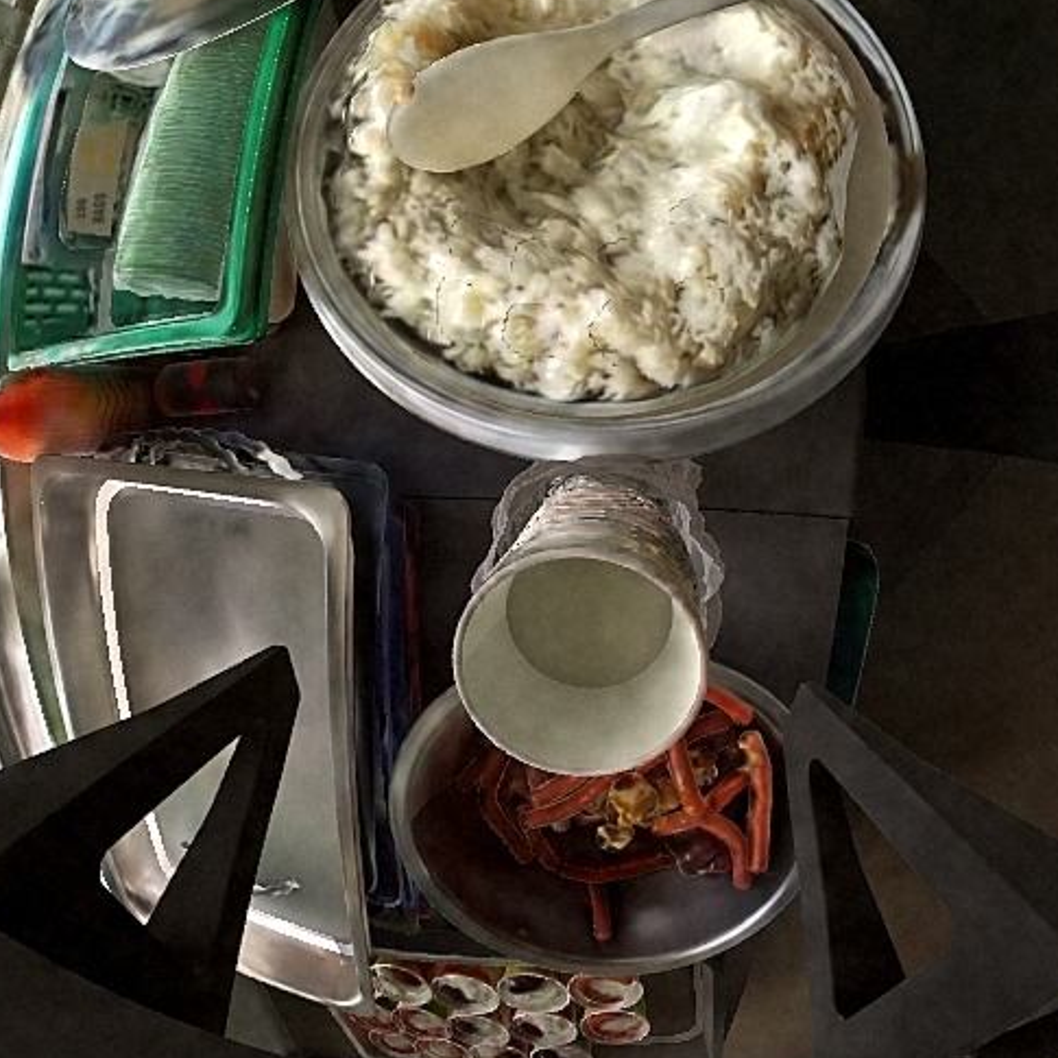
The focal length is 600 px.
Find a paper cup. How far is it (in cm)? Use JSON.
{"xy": [590, 677], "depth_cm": 25.8}
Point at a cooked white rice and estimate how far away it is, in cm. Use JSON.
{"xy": [738, 127], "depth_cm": 27.2}
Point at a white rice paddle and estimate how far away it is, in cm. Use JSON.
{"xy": [537, 70], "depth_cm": 26.8}
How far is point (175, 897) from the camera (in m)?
0.076
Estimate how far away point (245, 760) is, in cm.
9.4
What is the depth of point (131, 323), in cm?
41.3
